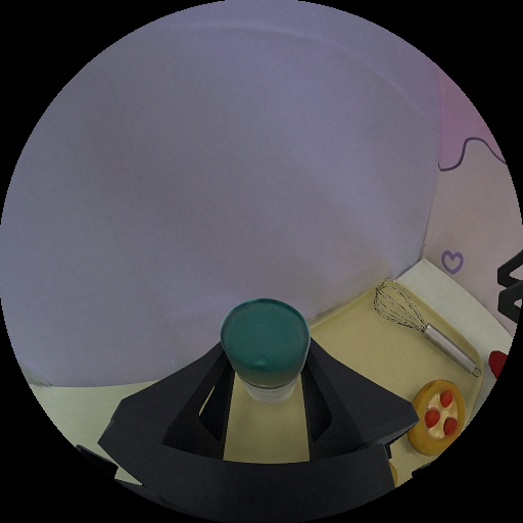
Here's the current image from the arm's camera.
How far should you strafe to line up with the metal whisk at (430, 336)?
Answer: Best guess: 18.3 cm to the right.
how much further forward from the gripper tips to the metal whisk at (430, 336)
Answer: The metal whisk at (430, 336) is 1.8 cm ahead.
